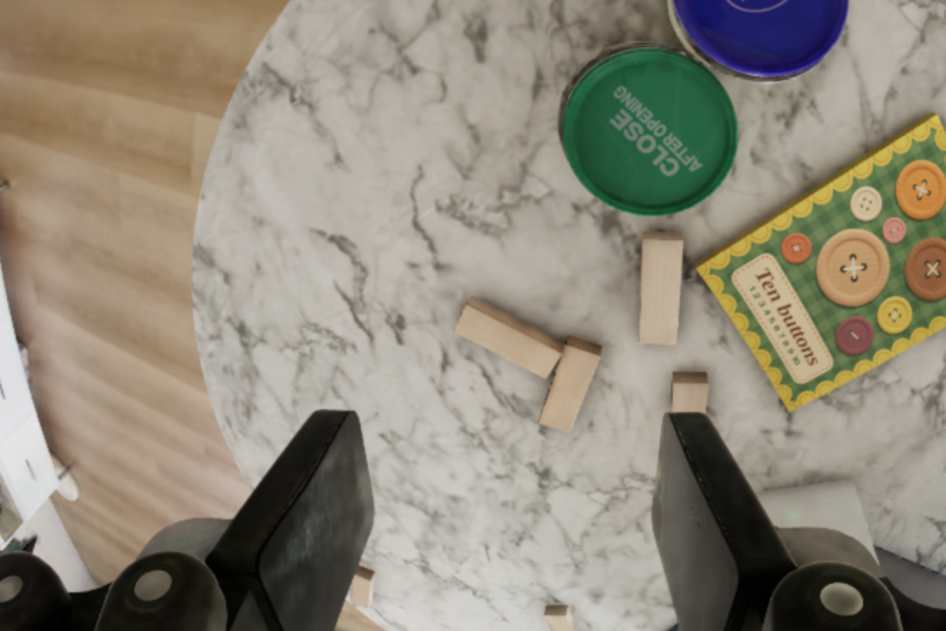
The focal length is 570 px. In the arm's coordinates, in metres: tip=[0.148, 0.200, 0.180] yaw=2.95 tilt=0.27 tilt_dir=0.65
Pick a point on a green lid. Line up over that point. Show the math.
Green lid: pixel (628, 142)
Where the gripper would land: (603, 160)
Error right in the image ~ 0.012 m
Error up in the image ~ 0.011 m
Image right, in the arm's axes = (cos(yaw), sin(yaw)) = (cos(2.95), sin(2.95)) = (-0.982, 0.190)
Image up, in the arm's axes = (-sin(yaw), cos(yaw)) = (-0.190, -0.982)
Move = error right * image right + error up * image up = 0.012 * (-0.982, 0.190) + 0.011 * (-0.190, -0.982) = (-0.014, -0.009) m
Goal = tip + move = (0.148, 0.200) + (-0.014, -0.009) = (0.134, 0.191) m
Length of the move = sqrt((-0.014)**2 + (-0.009)**2) = 0.017 m
Lined up before the move (within 0.02 m)? 0.017 < 0.02, so yes
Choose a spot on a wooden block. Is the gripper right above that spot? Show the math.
Wooden block: pixel (564, 404)
Where the gripper would land: (603, 160)
Error right in the image ~ -0.022 m
Error up in the image ~ -0.192 m
Image right, in the arm's axes = (cos(yaw), sin(yaw)) = (cos(2.95), sin(2.95)) = (-0.982, 0.190)
Image up, in the arm's axes = (-sin(yaw), cos(yaw)) = (-0.190, -0.982)
Move = error right * image right + error up * image up = -0.022 * (-0.982, 0.190) + (-0.192) * (-0.190, -0.982) = (0.058, 0.184) m
Goal = tip + move = (0.148, 0.200) + (0.058, 0.184) = (0.206, 0.384) m
Length of the move = sqrt(0.058**2 + 0.184**2) = 0.193 m
Lined up (within 0.02 m)? 0.193 >= 0.02, so no
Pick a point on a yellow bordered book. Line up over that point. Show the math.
Yellow bordered book: pixel (859, 269)
Where the gripper would land: (603, 160)
Error right in the image ~ 0.169 m
Error up in the image ~ -0.063 m
Image right, in the arm's axes = (cos(yaw), sin(yaw)) = (cos(2.95), sin(2.95)) = (-0.982, 0.190)
Image up, in the arm's axes = (-sin(yaw), cos(yaw)) = (-0.190, -0.982)
Move = error right * image right + error up * image up = 0.169 * (-0.982, 0.190) + (-0.063) * (-0.190, -0.982) = (-0.154, 0.094) m
Goal = tip + move = (0.148, 0.200) + (-0.154, 0.094) = (-0.006, 0.294) m
Length of the move = sqrt((-0.154)**2 + 0.094**2) = 0.180 m
Lined up before the move (within 0.02 m)? 0.180 >= 0.02, so no
